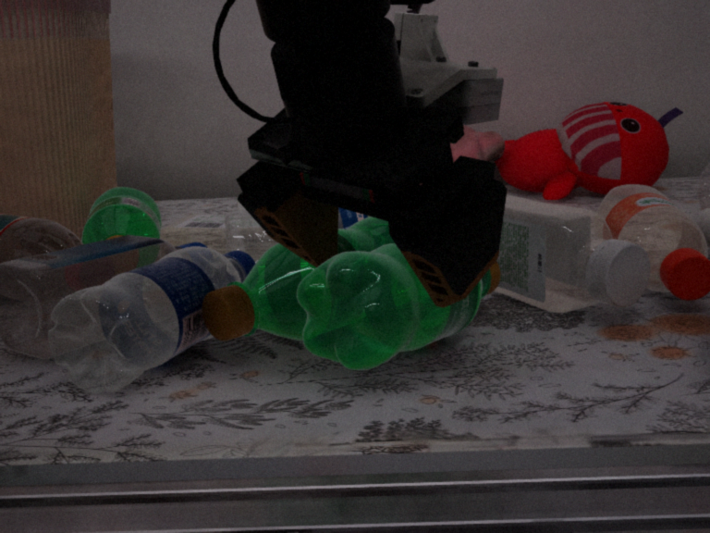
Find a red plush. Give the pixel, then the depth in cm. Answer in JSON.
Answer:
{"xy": [631, 134], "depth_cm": 90.9}

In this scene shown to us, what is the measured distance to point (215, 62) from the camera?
0.372 m

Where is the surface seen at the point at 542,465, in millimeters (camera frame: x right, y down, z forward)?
(82, 88, 373)

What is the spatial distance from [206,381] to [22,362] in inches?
5.03

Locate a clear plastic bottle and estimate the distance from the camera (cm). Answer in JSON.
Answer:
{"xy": [125, 325], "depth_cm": 43.6}

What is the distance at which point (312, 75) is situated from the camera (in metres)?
0.363

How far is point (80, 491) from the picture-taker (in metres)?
0.355

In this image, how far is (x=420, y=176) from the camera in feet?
1.233

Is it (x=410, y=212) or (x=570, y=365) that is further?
(x=570, y=365)

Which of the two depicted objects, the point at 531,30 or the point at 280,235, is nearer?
the point at 280,235

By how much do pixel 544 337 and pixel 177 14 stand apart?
2.377 ft

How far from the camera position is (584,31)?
104.0 centimetres

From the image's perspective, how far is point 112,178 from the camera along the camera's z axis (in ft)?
2.753

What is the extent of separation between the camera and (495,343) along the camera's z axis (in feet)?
1.650

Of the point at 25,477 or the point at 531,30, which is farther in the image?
the point at 531,30

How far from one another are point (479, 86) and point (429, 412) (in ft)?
0.550

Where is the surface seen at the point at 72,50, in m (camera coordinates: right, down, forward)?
(-0.240, -0.184, 0.722)

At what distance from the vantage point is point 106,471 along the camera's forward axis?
38.1 centimetres

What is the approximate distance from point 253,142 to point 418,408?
0.154 metres
